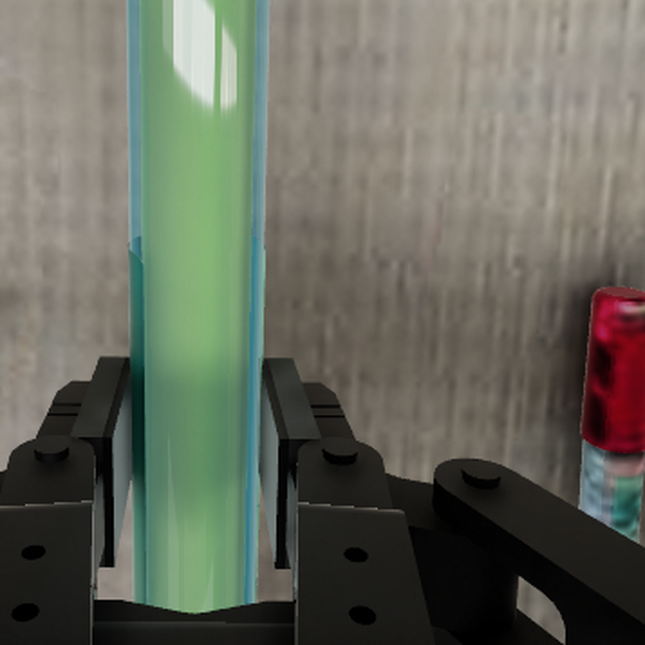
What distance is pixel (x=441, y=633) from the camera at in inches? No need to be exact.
5 inches

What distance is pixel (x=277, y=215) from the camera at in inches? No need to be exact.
8 inches

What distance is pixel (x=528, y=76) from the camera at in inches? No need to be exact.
8 inches

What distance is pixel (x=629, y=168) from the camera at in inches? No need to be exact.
9 inches

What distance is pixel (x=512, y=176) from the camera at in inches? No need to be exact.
9 inches

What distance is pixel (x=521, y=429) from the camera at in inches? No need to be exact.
10 inches

